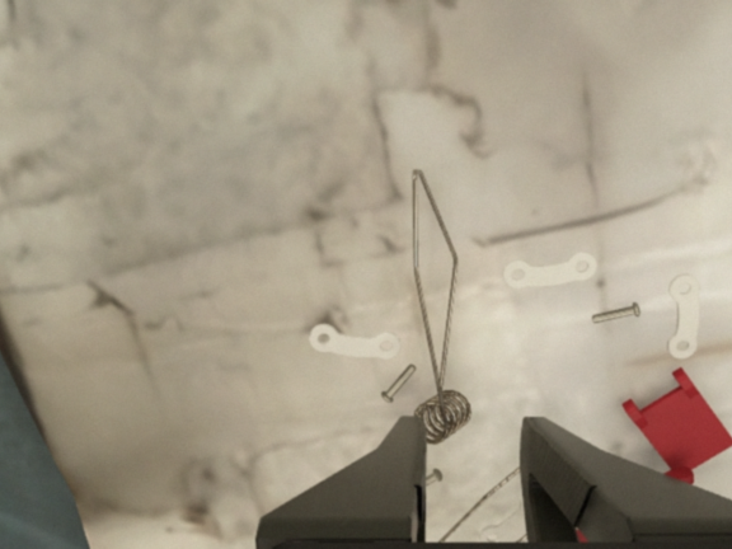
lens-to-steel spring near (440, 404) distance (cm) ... 19.0
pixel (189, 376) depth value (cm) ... 20.7
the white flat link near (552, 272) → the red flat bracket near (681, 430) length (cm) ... 5.5
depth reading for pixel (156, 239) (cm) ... 19.5
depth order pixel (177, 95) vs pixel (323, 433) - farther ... pixel (323, 433)
